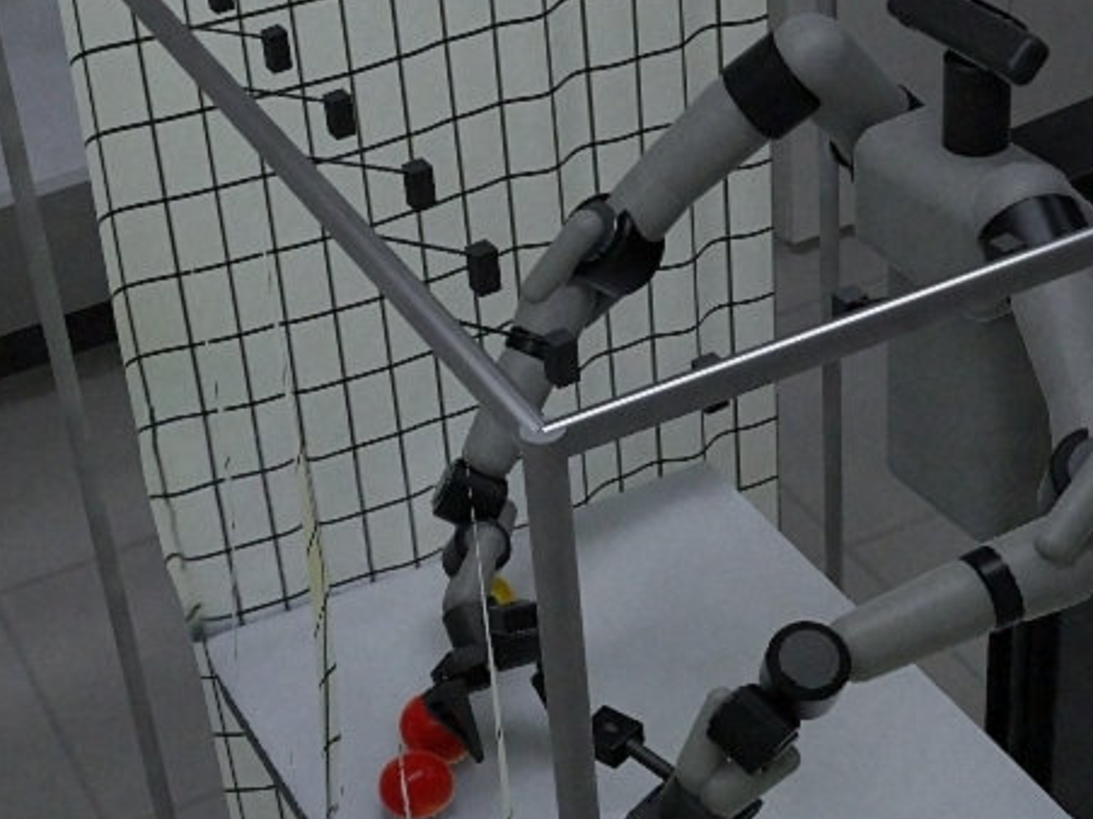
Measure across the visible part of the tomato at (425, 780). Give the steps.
True size ≈ 7.3 cm
Opposite edges: (382, 802), (450, 768)
Apparent size = √((450 − 382)² + (802 − 768)²) = 76 px
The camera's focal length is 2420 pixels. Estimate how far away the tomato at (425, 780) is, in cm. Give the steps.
Distance from the camera = focal length × true size ÷ apparent size = 2420 × 7.3 ÷ 76 = 232.4 cm
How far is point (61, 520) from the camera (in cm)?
401.6
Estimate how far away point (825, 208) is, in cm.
271.1
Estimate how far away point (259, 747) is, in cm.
244.6
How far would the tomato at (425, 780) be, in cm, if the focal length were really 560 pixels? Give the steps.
Distance from the camera = focal length × true size ÷ apparent size = 560 × 7.3 ÷ 76 = 53.8 cm
